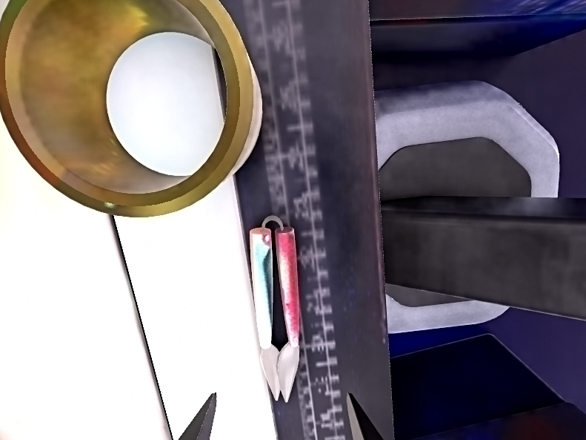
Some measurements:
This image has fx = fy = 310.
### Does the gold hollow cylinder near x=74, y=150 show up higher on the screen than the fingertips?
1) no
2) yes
2

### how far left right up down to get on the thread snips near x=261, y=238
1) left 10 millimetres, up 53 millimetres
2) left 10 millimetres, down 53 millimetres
1

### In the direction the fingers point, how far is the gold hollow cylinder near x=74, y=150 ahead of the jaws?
7 millimetres

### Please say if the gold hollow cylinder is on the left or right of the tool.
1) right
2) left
2

